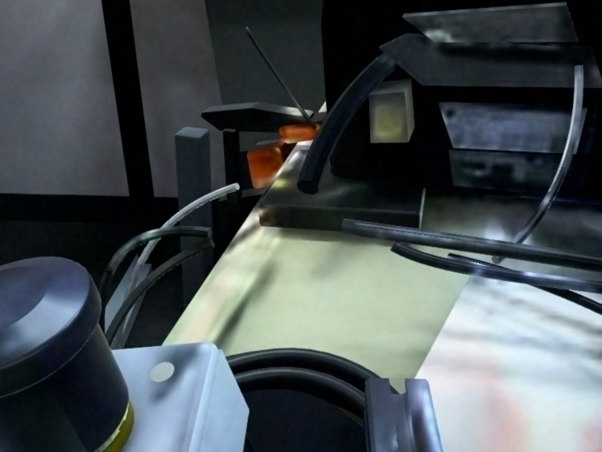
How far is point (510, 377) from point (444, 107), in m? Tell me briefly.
Between point (510, 377) and point (444, 107), the distance is 0.203 m.
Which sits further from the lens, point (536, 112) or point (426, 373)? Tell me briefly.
From the camera's viewpoint, the farther of point (426, 373) and point (536, 112) is point (536, 112).
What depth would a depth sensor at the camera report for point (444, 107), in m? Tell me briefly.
Seen from the camera, point (444, 107) lies at a depth of 0.453 m.
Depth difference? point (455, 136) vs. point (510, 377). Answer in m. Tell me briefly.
Relative to point (510, 377), point (455, 136) is further back by 0.149 m.
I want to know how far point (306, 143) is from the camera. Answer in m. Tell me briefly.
Along the camera's viewing axis, point (306, 143) is 0.636 m out.
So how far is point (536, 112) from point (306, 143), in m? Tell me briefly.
From point (536, 112) to point (306, 143) it is 0.246 m.
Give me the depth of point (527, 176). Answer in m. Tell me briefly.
In camera coordinates, point (527, 176) has a depth of 0.465 m.
